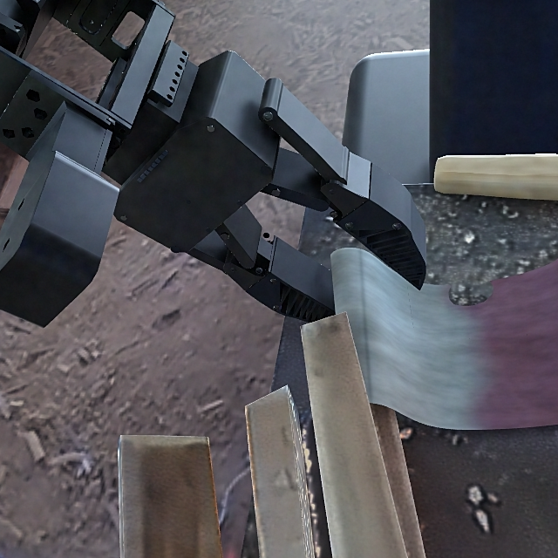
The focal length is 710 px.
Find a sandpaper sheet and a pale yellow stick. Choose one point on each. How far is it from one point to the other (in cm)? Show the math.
Sandpaper sheet: pixel (466, 367), depth ≈ 38.3 cm
Pale yellow stick: pixel (557, 174), depth ≈ 42.0 cm
Difference in the image plane ≈ 12.8 cm
Depth difference = 42.0 - 38.3 = 3.7 cm
Total distance = sqrt(difference in the image plane^2 + depth difference^2) = sqrt(12.8^2 + 3.7^2) = 13.3 cm
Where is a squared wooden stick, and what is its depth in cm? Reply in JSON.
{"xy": [289, 499], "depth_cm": 33.8}
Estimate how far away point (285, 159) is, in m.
0.343
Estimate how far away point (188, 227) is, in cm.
34.3
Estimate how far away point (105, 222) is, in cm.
24.8
